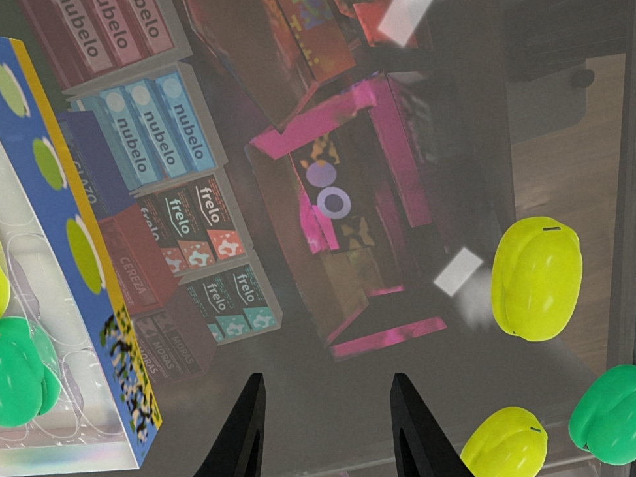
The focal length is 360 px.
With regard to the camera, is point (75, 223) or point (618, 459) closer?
point (75, 223)

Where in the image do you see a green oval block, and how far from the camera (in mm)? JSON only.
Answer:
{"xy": [12, 378], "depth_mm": 161}

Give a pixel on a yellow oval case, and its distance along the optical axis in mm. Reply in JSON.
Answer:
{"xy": [520, 282], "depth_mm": 151}

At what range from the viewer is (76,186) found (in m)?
0.15

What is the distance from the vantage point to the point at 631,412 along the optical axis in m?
0.18

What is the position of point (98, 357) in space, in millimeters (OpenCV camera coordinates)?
(-97, 53, 155)

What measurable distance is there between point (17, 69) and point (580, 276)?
0.749 ft

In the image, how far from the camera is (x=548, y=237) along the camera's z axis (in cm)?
14.6

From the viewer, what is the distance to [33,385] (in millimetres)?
171

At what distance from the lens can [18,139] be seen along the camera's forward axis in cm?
13.0

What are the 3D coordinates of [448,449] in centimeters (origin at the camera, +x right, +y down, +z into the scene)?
(3.0, 4.9, 7.9)

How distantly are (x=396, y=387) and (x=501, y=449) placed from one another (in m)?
0.13

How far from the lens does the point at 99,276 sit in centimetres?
16.2

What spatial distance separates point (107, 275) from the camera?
168 millimetres

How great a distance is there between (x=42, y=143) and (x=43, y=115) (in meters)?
0.01

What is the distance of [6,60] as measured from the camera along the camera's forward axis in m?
0.13

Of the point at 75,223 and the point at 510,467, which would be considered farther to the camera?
the point at 510,467

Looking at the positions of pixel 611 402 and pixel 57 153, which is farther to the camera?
pixel 611 402
